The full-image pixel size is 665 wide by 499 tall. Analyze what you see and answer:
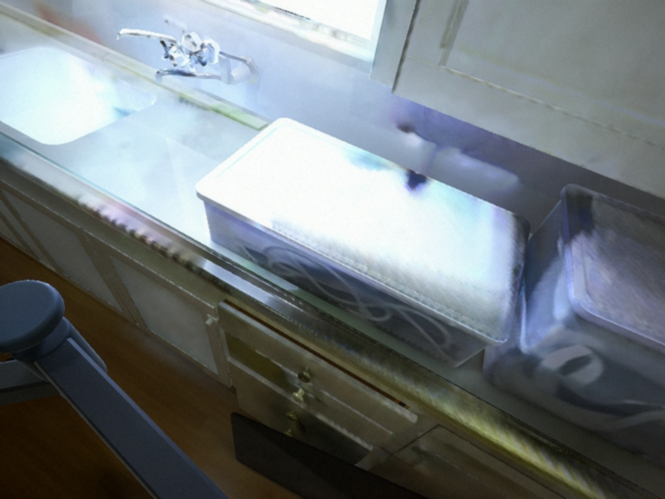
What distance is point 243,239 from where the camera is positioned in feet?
2.100

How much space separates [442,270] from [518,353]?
0.538 feet

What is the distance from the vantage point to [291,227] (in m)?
0.582

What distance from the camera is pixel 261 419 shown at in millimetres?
1245

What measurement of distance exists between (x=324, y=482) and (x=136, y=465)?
93.2 cm

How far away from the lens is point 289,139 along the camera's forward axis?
0.730 metres

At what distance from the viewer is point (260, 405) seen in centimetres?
112.5

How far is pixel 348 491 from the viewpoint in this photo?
0.900 meters

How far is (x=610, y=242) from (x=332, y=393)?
1.845ft

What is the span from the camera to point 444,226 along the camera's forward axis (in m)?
0.629

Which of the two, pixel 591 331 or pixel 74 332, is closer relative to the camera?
pixel 74 332

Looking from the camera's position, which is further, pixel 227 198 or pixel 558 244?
pixel 227 198

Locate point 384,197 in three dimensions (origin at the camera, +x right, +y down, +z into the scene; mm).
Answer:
(101, -101, 658)

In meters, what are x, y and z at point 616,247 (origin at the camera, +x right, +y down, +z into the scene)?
(0.399, -0.003, 0.479)

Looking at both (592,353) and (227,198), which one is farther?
(227,198)

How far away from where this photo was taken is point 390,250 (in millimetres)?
578

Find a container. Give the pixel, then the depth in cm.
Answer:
(390,218), 62.4 cm

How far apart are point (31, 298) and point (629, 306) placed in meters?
0.569
